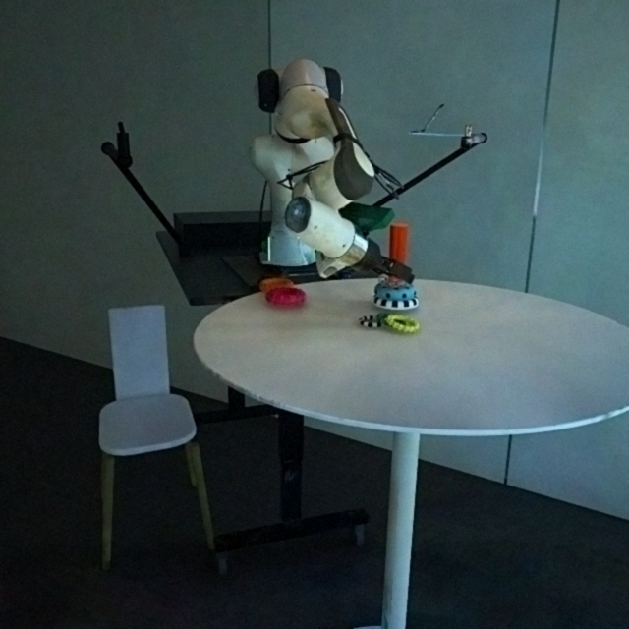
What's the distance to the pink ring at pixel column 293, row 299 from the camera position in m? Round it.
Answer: Around 1.4 m.
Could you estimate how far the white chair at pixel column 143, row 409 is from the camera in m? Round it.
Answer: Approximately 2.3 m.
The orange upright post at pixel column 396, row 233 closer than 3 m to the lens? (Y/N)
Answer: Y
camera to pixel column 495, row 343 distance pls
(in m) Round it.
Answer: About 1.2 m from the camera.
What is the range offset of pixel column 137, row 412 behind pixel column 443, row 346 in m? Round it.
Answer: Close to 1.1 m.
